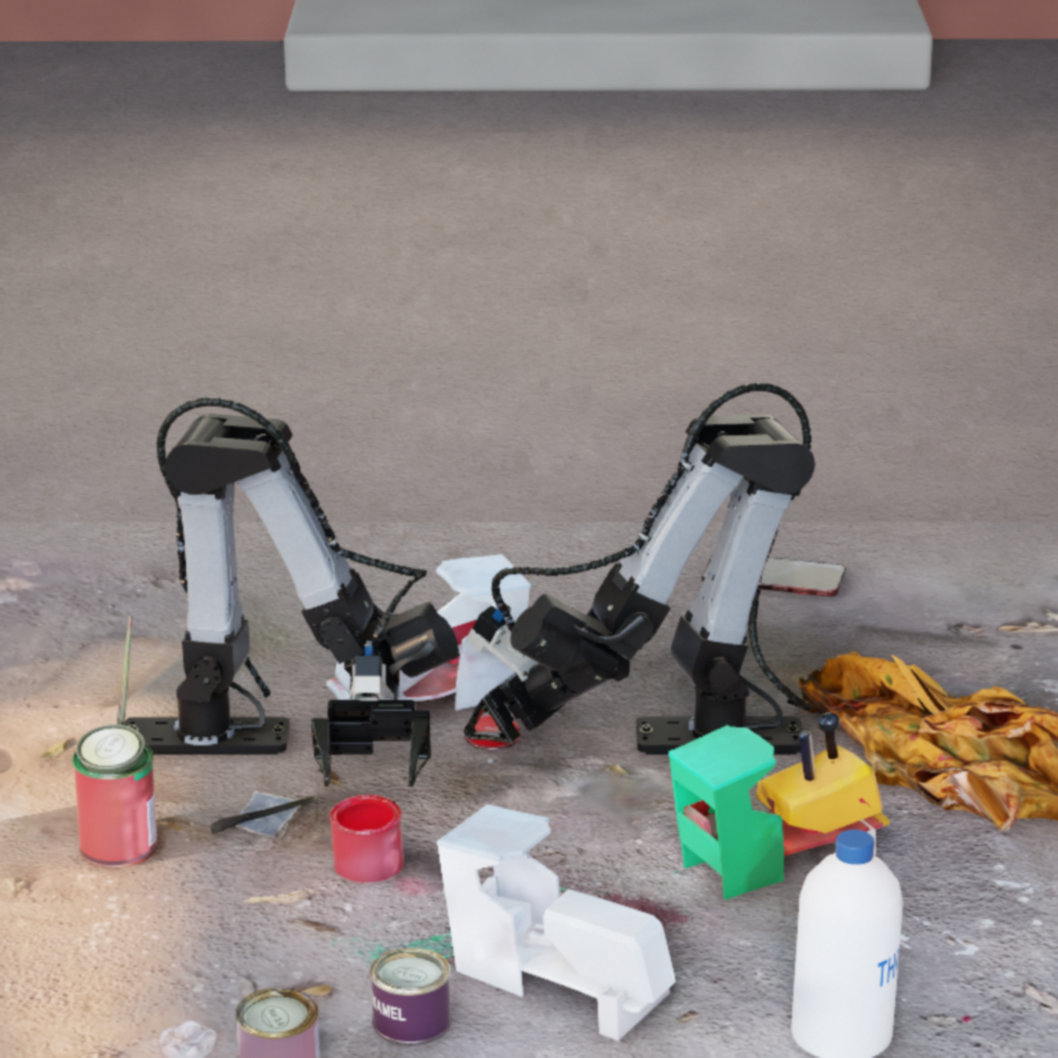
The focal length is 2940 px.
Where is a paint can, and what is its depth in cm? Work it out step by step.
Pixel: (423, 987)
Edge pixels: (409, 947), (411, 1045)
Apparent size = sqrt((411 - 409)**2 + (1045 - 947)**2) = 98 px
Actual size ~ 10.2 cm
Depth = focal length * actual size / apparent size = 2940 * 10.2 / 98 = 306.0 cm
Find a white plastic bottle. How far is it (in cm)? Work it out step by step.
Pixel: (847, 907)
Edge pixels: (796, 953), (897, 959)
Apparent size = sqrt((897 - 796)**2 + (959 - 953)**2) = 101 px
Actual size ~ 10.1 cm
Depth = focal length * actual size / apparent size = 2940 * 10.1 / 101 = 294.0 cm
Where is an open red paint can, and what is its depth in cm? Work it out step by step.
Pixel: (364, 820)
Edge pixels: (364, 794), (369, 884)
Apparent size = sqrt((369 - 364)**2 + (884 - 794)**2) = 90 px
Actual size ~ 10.4 cm
Depth = focal length * actual size / apparent size = 2940 * 10.4 / 90 = 339.7 cm
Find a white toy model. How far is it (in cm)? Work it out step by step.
Pixel: (571, 938)
Edge pixels: (441, 837), (638, 1020)
Apparent size = sqrt((638 - 441)**2 + (1020 - 837)**2) = 269 px
Actual size ~ 27.5 cm
Depth = focal length * actual size / apparent size = 2940 * 27.5 / 269 = 300.6 cm
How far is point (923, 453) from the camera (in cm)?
430.1
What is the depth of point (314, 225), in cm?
521.1
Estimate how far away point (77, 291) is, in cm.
492.0
